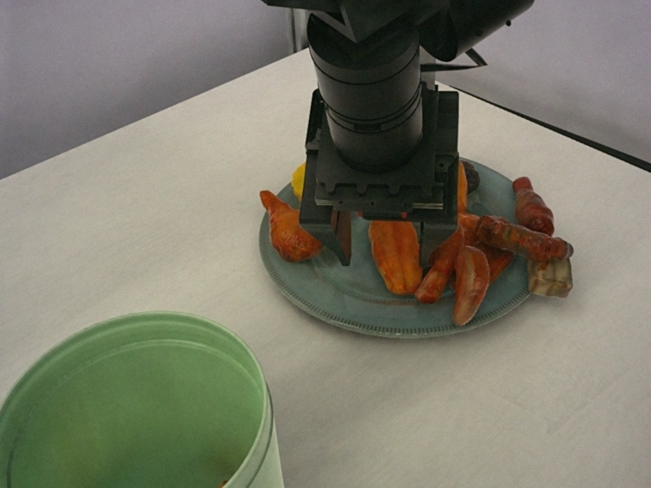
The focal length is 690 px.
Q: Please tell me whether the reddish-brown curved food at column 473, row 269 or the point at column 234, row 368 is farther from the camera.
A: reddish-brown curved food at column 473, row 269
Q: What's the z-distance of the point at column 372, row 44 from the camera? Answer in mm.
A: 337
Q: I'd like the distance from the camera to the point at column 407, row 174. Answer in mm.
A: 426
